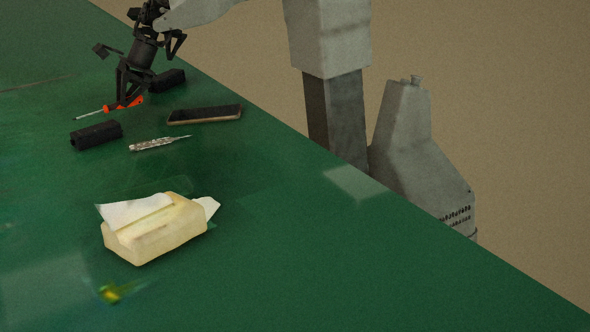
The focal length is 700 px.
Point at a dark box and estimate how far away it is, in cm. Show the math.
Location: (106, 138)
Endpoints: (70, 144), (122, 134)
Size in the image = √((122 - 70)² + (144 - 134)²) = 53 px
Physical size ≈ 11.4 cm
Depth = focal length · physical size / size in the image = 700 · 11.4 / 53 = 150.6 cm
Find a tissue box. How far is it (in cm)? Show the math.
Location: (144, 232)
Endpoints: (103, 237), (206, 219)
Size in the image = √((206 - 103)² + (237 - 219)²) = 105 px
Physical size ≈ 16.6 cm
Depth = focal length · physical size / size in the image = 700 · 16.6 / 105 = 110.7 cm
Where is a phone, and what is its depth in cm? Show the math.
Location: (232, 111)
Endpoints: (167, 118), (241, 110)
Size in the image = √((241 - 167)² + (118 - 110)²) = 74 px
Physical size ≈ 17.1 cm
Depth = focal length · physical size / size in the image = 700 · 17.1 / 74 = 161.8 cm
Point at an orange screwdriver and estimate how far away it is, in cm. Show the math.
Location: (113, 106)
Endpoints: (72, 118), (120, 104)
Size in the image = √((120 - 72)² + (118 - 104)²) = 50 px
Physical size ≈ 11.0 cm
Depth = focal length · physical size / size in the image = 700 · 11.0 / 50 = 154.0 cm
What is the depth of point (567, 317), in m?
0.867
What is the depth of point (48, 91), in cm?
193.6
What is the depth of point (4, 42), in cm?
253.3
